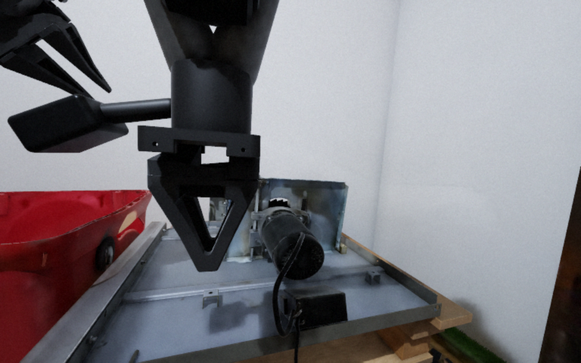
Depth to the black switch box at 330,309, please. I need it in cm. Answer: 33.5
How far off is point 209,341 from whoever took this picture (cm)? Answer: 31.5
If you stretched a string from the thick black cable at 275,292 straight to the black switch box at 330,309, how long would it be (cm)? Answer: 11.7
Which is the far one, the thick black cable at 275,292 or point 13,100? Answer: point 13,100
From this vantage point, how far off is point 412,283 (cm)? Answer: 48.7
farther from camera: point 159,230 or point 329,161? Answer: point 329,161
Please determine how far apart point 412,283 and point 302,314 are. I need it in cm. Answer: 30.8
